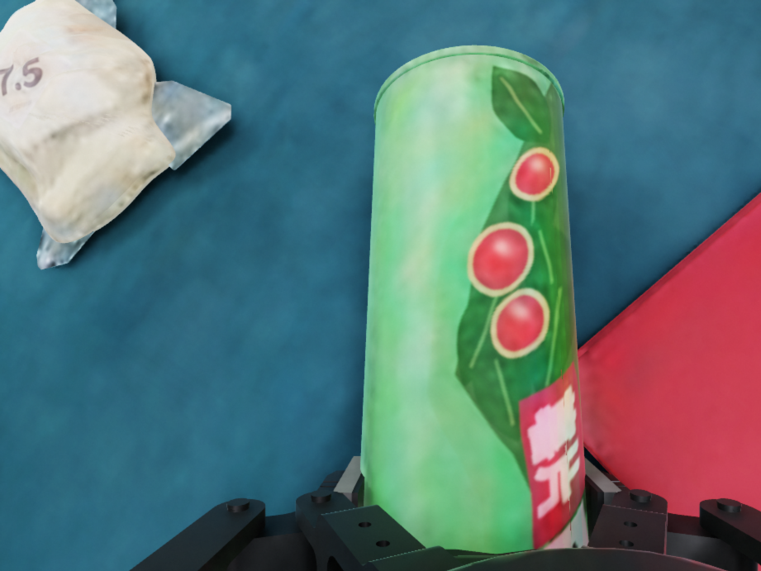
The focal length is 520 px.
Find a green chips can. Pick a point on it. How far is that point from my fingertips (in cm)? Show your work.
Where the fingertips would meet: at (467, 487), depth ≈ 16.9 cm
Green chips can: at (489, 183), depth ≈ 14.6 cm
Ahead = object depth - fingertip depth = 14.6 - 16.9 = -2.3 cm
Right of the fingertips ≈ 0.4 cm
Down from the fingertips ≈ -9.3 cm
Distance = sqrt(ahead^2 + right^2 + down^2) = sqrt((-2.3)^2 + 0.4^2 + (-9.3)^2) = 9.6 cm
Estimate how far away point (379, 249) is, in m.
0.158
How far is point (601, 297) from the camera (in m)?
0.200
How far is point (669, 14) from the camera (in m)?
0.226
